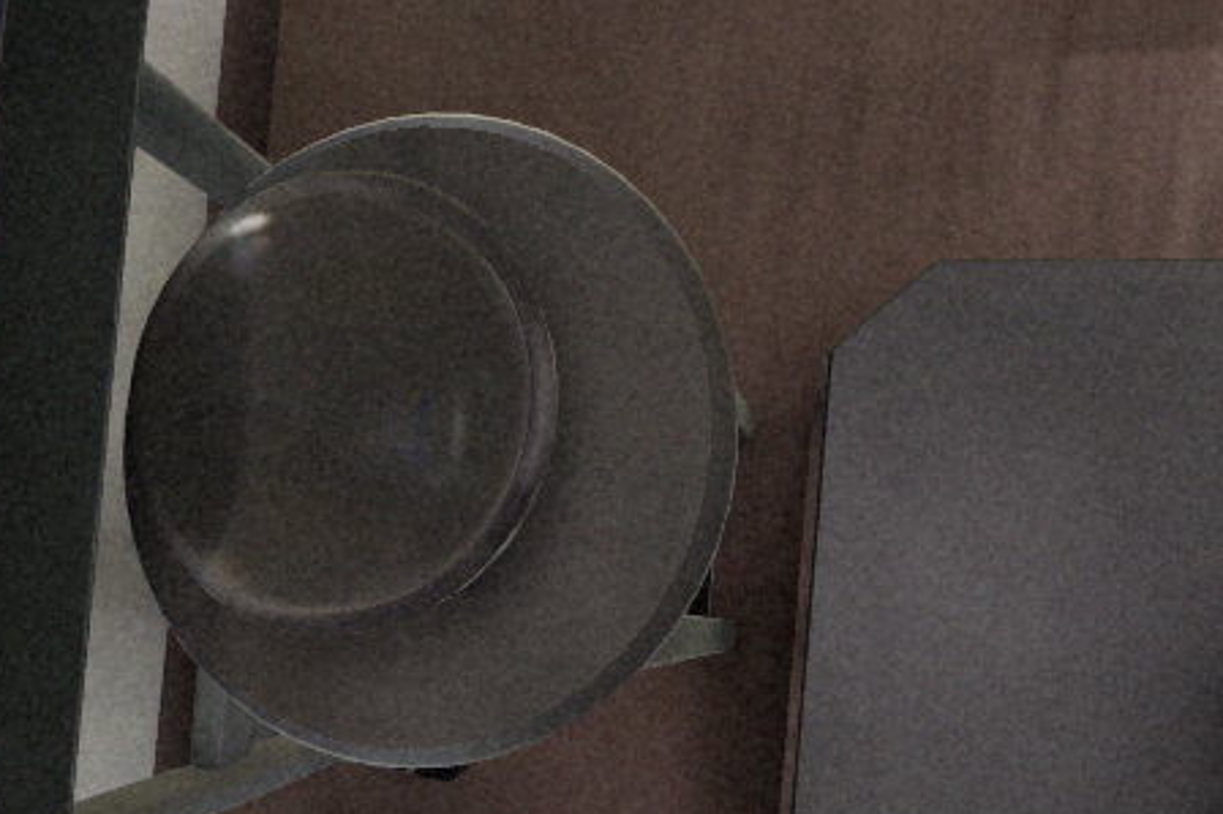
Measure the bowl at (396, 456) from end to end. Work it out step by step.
Actual span ≈ 14.0 cm
Opposite edges: (343, 171), (343, 633)
Apparent span = 633 − 171 = 462 px
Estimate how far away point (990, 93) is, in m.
0.809
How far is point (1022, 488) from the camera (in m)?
0.561
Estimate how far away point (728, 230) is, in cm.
86.6
